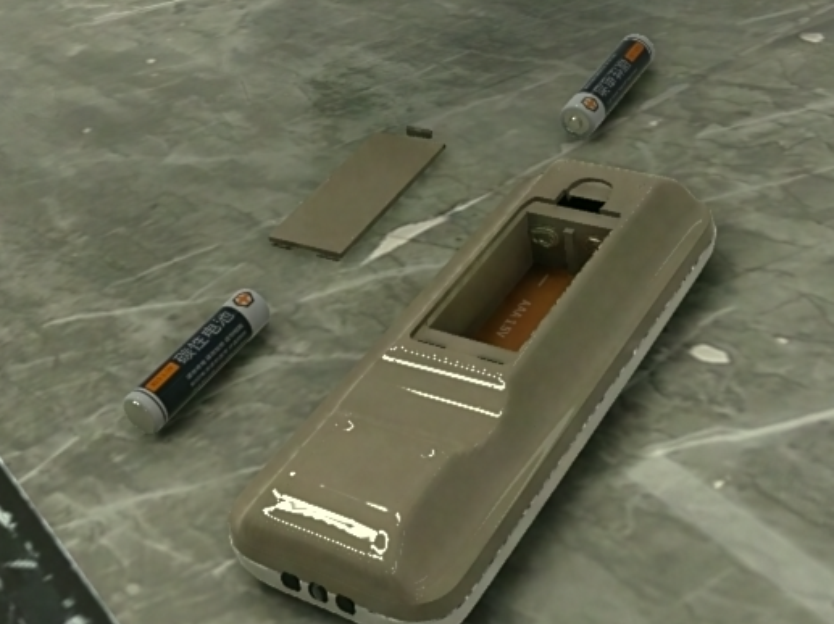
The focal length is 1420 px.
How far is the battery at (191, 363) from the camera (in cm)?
33.9
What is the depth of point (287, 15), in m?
0.49
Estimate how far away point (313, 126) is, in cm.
42.0
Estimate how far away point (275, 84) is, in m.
0.45
